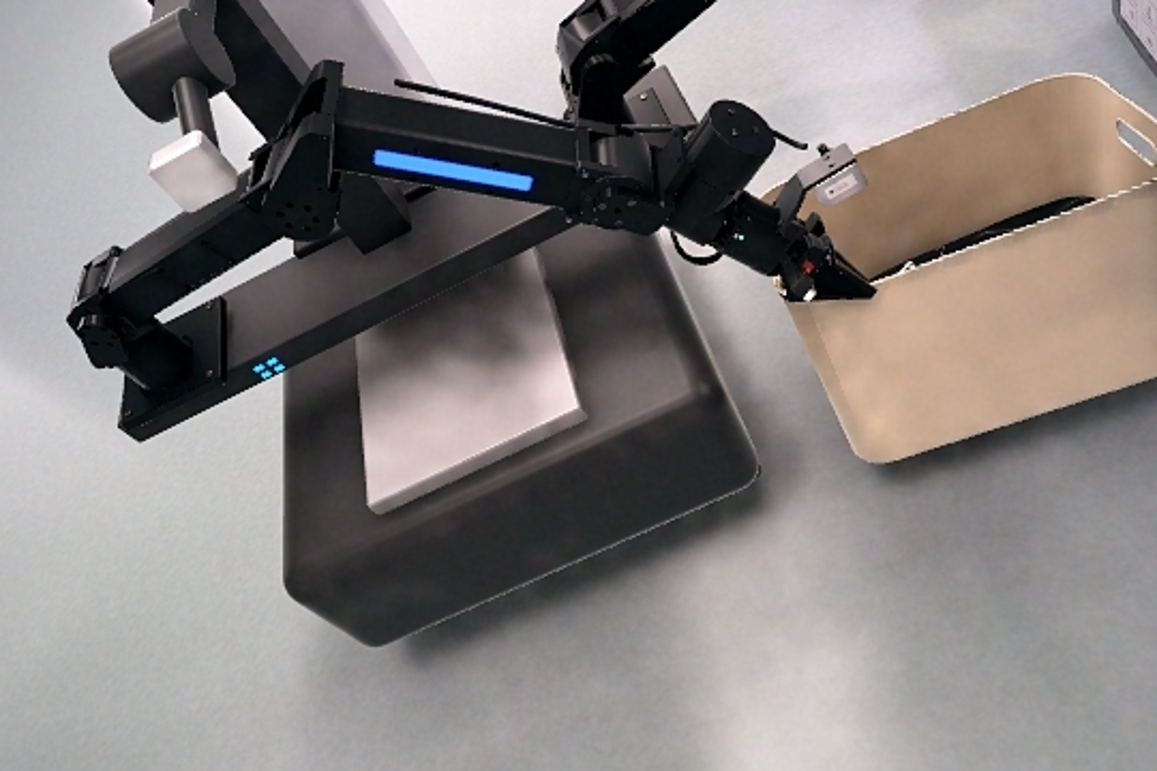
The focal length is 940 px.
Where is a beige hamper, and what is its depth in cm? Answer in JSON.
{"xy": [1027, 303], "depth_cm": 85.3}
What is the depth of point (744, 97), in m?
1.52
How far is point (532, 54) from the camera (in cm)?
187.5
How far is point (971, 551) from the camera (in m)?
0.95
